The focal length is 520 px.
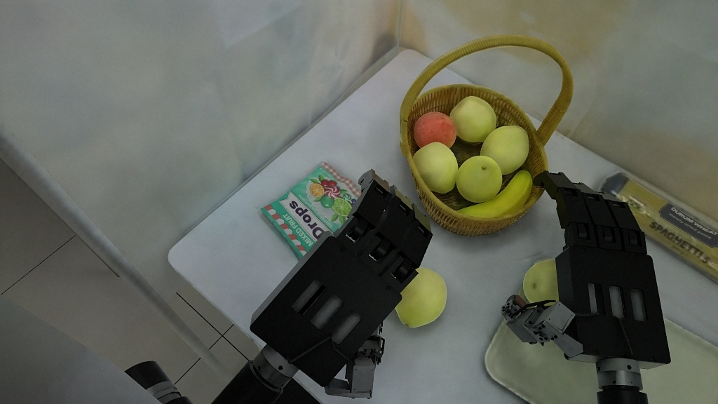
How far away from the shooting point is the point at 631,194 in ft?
2.755

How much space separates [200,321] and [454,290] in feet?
3.201

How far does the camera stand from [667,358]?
58.6 cm

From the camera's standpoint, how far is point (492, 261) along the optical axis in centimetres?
81.5

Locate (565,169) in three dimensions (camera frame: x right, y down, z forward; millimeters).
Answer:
(357, -56, 904)

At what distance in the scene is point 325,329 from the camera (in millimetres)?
557

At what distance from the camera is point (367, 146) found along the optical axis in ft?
3.050

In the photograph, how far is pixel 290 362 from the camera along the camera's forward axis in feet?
1.775

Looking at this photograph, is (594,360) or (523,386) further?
(523,386)

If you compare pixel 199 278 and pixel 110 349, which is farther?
pixel 110 349

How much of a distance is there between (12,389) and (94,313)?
1637 mm

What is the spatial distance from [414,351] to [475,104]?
41.4cm

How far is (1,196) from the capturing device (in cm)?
174.1

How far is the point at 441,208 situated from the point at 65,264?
1.340 m

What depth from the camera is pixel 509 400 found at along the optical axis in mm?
709

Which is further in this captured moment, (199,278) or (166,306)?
(166,306)

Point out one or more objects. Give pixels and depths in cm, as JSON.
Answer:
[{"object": "yellow-green fruit", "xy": [478, 189], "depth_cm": 80.6}, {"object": "pale green fruit", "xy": [507, 153], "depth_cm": 83.3}]

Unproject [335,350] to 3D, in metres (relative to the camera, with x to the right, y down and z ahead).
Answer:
(-0.025, 0.158, 0.557)
